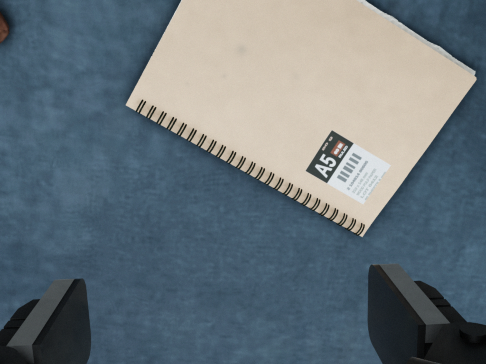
The tan spiral notebook @ (347, 125) closer than 9 inches to the fingertips?
(1) Yes (2) No

2

teleop check: sideways distance from claw to pixel (342, 242)?
(1) left 3.9 inches (2) right 3.9 inches

2

20 inches forward along the gripper axis — would that still leave it short of pixel (316, 9)?
(1) Yes (2) No

2

Estimate depth: pixel (257, 218).
(1) 32.0 inches (2) 10.2 inches (3) 18.0 inches

3

Before grasping pixel (316, 9), should you move the gripper right?
(1) No (2) Yes

2

Is the target, pixel (257, 218), left or right of where the fingers are?
(1) left (2) right

2

